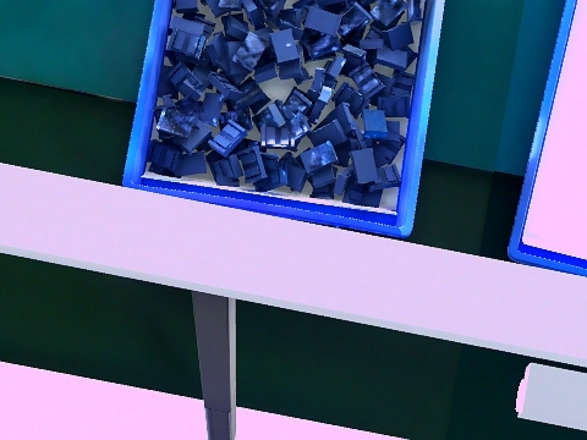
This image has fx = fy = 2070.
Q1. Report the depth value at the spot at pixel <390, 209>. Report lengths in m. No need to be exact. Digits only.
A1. 2.8

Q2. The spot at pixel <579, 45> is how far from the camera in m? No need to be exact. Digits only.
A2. 2.9

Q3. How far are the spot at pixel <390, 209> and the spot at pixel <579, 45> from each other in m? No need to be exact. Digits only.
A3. 0.4

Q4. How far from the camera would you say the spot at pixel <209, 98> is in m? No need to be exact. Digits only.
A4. 2.8

